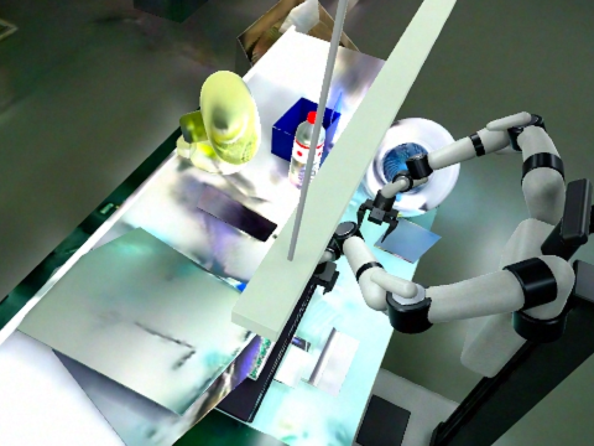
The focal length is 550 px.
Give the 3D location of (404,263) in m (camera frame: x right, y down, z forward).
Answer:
(0.347, 0.131, 1.811)

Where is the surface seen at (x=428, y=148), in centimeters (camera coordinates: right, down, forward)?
(44.7, -25.5, 190.2)

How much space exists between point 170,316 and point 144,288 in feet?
0.291

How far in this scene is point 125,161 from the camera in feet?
9.892

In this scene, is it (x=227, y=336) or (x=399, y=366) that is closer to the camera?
(x=227, y=336)

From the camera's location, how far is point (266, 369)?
1.429 meters

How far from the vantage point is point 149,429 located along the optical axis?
0.923 meters

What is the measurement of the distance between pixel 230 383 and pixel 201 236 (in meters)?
0.361

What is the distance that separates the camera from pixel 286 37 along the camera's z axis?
1.829 metres

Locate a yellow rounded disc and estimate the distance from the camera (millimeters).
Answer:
(224,92), 1231 millimeters

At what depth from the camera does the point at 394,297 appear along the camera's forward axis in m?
1.054

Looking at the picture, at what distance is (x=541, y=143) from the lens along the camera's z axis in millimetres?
1346

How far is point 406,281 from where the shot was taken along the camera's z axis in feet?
3.439

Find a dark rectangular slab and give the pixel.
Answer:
[224,212]

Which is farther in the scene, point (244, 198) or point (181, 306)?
point (244, 198)

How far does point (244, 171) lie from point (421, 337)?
1.481m

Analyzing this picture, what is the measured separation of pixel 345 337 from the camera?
1.591m

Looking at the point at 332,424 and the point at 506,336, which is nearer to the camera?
the point at 506,336

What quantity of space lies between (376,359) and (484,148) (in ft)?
2.133
